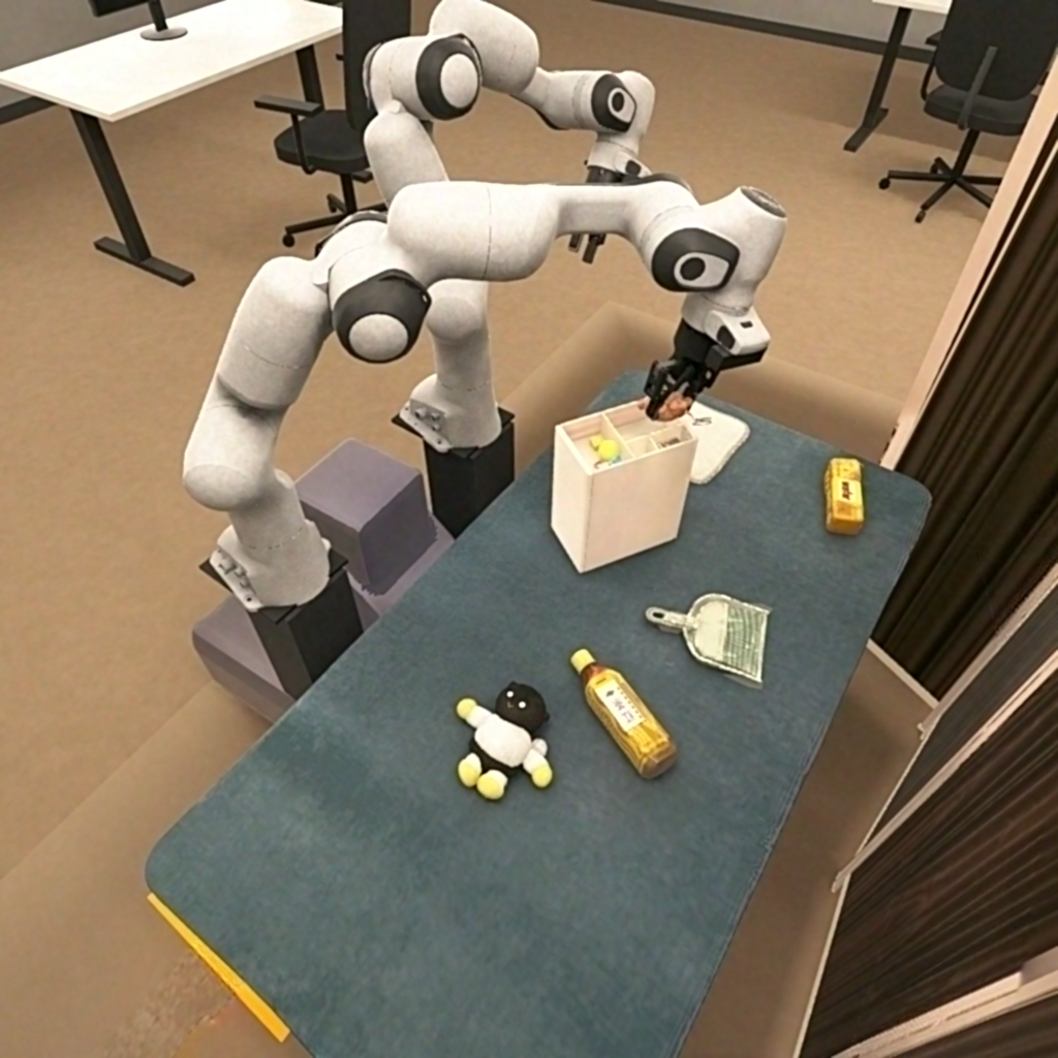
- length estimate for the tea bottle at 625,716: 0.2 meters.
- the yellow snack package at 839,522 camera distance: 1.4 meters.
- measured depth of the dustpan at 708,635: 1.3 meters.
